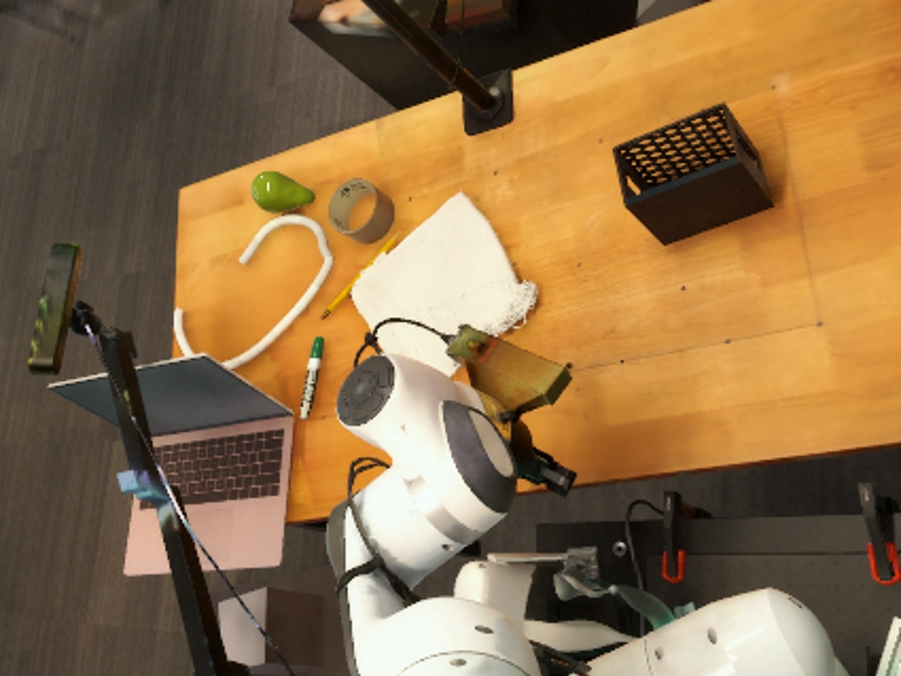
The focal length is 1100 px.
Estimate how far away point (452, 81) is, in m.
1.46
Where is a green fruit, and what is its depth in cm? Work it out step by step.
Position in the image: (280, 189)
Edge pixels: (252, 181), (299, 205)
Size in the image = √((299 - 252)² + (205 - 181)²) = 53 px
Physical size ≈ 8.1 cm
Depth = focal length · physical size / size in the image = 1100 · 8.1 / 53 = 168.1 cm
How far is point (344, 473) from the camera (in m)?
1.54
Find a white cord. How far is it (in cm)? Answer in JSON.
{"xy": [314, 289], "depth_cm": 164.1}
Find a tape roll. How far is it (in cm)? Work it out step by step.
Position in the image: (382, 215)
Edge pixels: (338, 188), (384, 235)
Size in the image = √((384 - 338)² + (235 - 188)²) = 66 px
Physical size ≈ 10.1 cm
Depth = focal length · physical size / size in the image = 1100 · 10.1 / 66 = 168.3 cm
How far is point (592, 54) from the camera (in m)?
1.49
